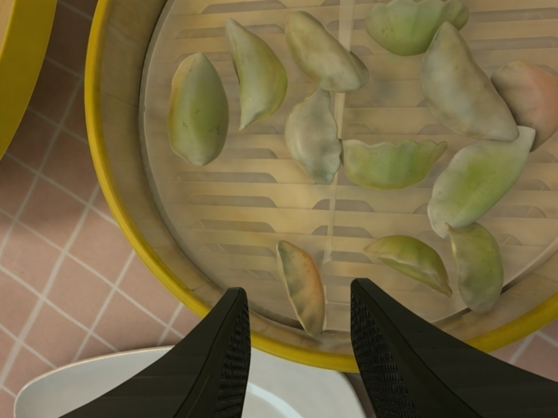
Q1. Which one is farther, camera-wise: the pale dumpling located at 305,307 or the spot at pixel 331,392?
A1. the spot at pixel 331,392

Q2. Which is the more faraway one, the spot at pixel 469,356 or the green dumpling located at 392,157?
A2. the green dumpling located at 392,157

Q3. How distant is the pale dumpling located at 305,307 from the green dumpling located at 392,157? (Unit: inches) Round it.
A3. 3 inches

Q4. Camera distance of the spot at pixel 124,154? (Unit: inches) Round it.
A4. 7 inches

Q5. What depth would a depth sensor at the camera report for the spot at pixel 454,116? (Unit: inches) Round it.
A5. 6 inches

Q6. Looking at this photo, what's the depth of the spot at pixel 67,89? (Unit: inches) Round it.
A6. 10 inches

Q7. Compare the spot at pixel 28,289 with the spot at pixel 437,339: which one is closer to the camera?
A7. the spot at pixel 437,339

